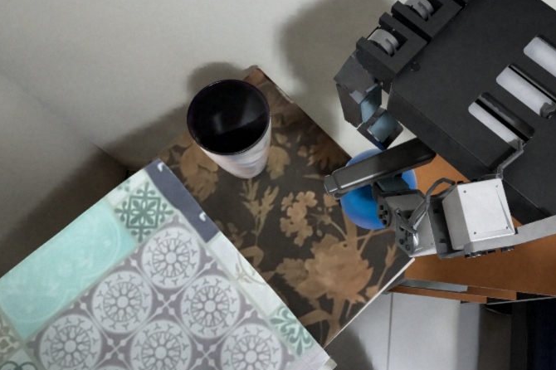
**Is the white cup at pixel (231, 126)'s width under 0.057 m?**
no

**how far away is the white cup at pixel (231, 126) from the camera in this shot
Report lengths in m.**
0.586 m, roughly.

